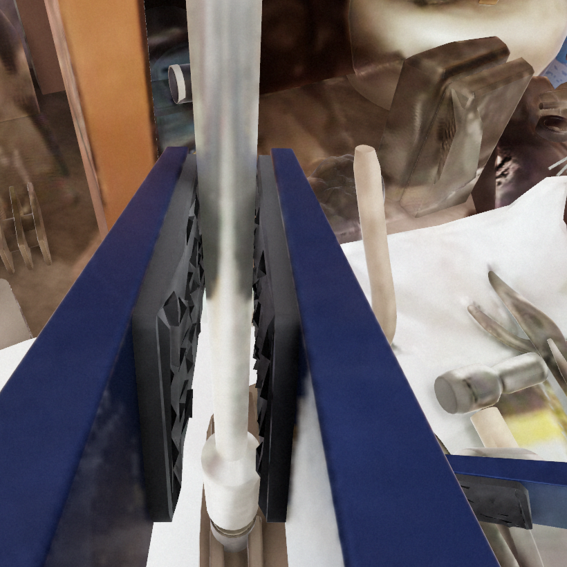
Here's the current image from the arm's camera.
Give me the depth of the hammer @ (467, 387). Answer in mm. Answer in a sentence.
The distance from the camera to the hammer @ (467, 387) comes out to 367 millimetres.
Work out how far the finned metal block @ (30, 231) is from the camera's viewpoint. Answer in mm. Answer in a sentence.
The distance from the camera to the finned metal block @ (30, 231) comes out to 546 millimetres.
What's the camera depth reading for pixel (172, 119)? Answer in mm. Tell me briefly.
Pixel (172, 119) lies at roughly 529 millimetres from the camera.
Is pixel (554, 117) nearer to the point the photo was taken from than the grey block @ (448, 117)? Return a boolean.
false
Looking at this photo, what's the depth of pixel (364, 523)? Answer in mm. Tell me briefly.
Pixel (364, 523) is at a depth of 26 millimetres.
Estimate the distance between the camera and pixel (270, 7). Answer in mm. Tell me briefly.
The z-distance from the camera to pixel (270, 7) is 677 millimetres.
